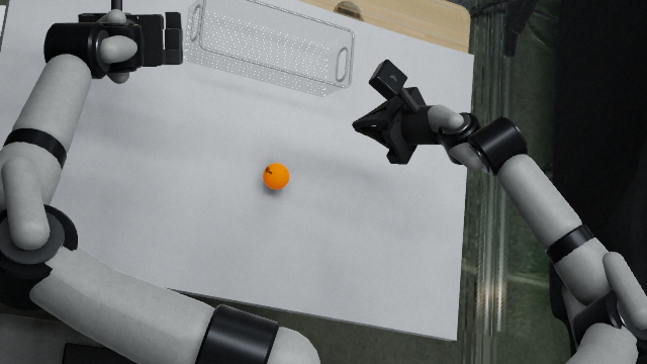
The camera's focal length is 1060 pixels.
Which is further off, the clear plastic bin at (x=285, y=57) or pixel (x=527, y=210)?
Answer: the clear plastic bin at (x=285, y=57)
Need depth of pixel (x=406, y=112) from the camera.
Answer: around 1.51 metres
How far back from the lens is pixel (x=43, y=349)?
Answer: around 1.82 metres
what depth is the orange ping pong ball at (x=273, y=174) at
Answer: around 1.59 metres
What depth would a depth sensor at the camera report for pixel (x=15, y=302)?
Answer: around 1.01 metres
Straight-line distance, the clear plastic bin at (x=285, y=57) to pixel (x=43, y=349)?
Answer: around 0.66 metres
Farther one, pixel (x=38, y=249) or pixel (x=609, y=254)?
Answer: pixel (x=609, y=254)
